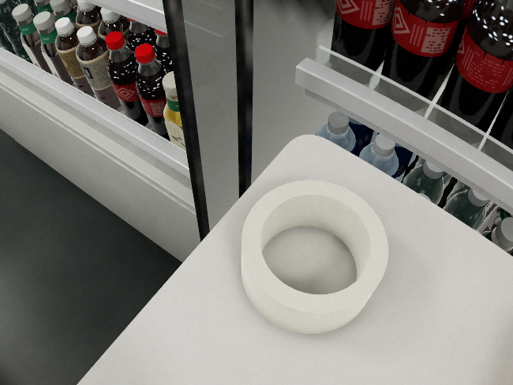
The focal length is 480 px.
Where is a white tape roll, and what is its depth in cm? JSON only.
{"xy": [308, 316], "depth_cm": 31.1}
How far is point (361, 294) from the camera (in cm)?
30.7
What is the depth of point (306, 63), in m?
0.497
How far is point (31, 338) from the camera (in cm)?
114.2
